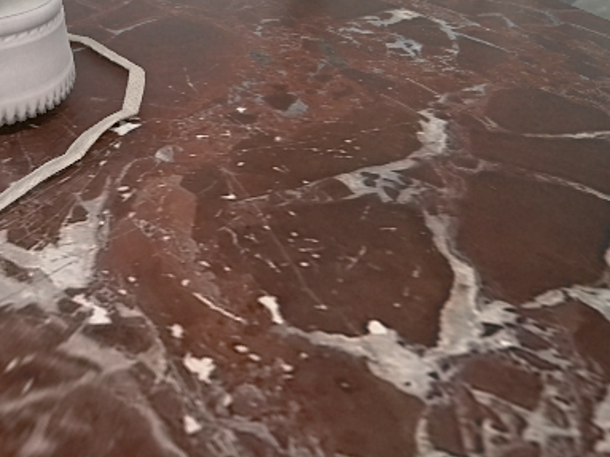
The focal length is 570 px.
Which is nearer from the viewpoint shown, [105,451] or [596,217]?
[105,451]

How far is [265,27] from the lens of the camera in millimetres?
313

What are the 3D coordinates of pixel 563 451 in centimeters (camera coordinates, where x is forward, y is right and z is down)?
(14.4, 6.0, 5.2)

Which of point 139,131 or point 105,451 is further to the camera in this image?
point 139,131

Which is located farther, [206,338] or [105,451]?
[206,338]

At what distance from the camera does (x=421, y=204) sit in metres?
0.210

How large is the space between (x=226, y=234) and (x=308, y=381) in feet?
0.180

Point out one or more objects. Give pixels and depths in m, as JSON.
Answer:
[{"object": "white shoelace", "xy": [58, 164], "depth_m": 0.175}]

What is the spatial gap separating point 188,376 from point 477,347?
7.9 cm

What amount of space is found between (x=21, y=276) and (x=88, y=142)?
6.1 centimetres

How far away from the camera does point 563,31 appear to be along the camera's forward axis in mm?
409

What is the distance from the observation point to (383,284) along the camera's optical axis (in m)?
0.174

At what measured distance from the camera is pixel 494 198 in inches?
8.81

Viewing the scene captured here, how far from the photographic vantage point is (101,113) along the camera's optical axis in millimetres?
212

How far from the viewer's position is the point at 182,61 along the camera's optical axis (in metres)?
0.261

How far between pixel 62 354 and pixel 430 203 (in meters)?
0.137

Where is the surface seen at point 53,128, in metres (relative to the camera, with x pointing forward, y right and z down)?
(0.199, -0.093, -0.037)

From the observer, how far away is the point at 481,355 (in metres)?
0.161
